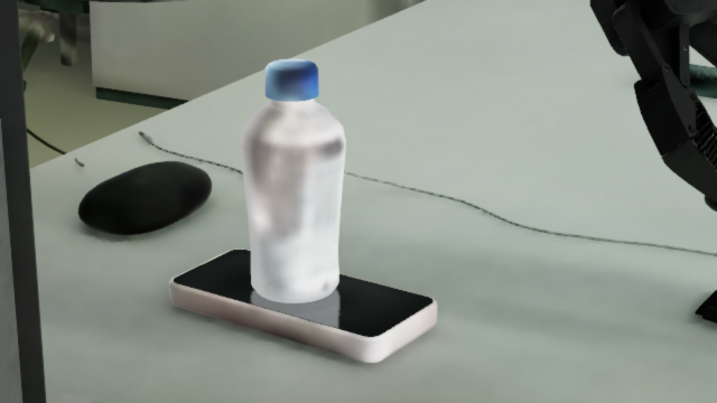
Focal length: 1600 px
i need the depth for the black mouse at column 137, row 213
In cm, please. Number only. 114.1
how far is the black mouse at column 137, row 213 from the water bottle at column 287, row 246 in real life
In cm, please. Number only. 20.5
I'm wondering how far the spot at column 671, row 68 is from the phone at column 379, row 329. In cm, please. Number only. 24.3
What distance is there between the spot at column 260, row 315 and the spot at column 664, row 108? In cm, please. Number only. 27.7
Estimate how far the spot at column 42, row 382 lies from the spot at column 9, row 109 in the physical scene. In cm, please. Number only. 10.6
Tell me how far into the scene the spot at column 196, row 158 sits, measured from the camera. In cm, please. Number only. 130.6
